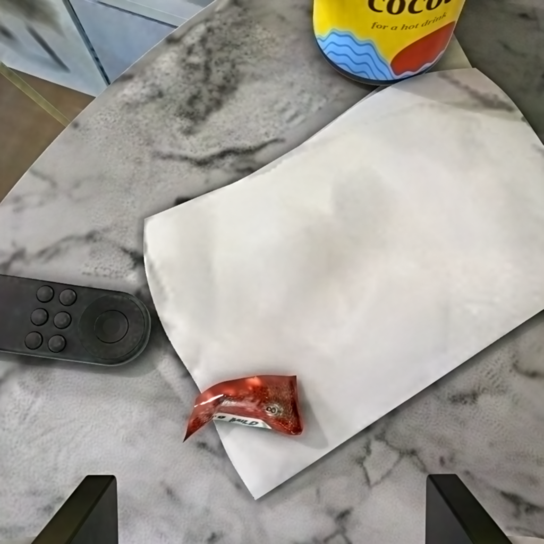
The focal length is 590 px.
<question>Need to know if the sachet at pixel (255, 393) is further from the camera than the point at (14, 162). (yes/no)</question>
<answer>No</answer>
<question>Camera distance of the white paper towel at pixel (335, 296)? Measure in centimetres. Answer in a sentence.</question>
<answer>Relative to the camera, the white paper towel at pixel (335, 296) sits at a depth of 30.3 cm.</answer>
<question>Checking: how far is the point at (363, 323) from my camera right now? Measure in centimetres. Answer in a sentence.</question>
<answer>The photo places the point at (363, 323) at a depth of 29.9 cm.</answer>
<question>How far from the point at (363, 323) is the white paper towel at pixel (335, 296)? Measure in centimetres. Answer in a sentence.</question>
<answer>The white paper towel at pixel (335, 296) and the point at (363, 323) sit about 2.0 cm from each other.</answer>
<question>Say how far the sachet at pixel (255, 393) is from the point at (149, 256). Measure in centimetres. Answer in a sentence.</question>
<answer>The Euclidean distance from the sachet at pixel (255, 393) to the point at (149, 256) measures 9.3 cm.</answer>
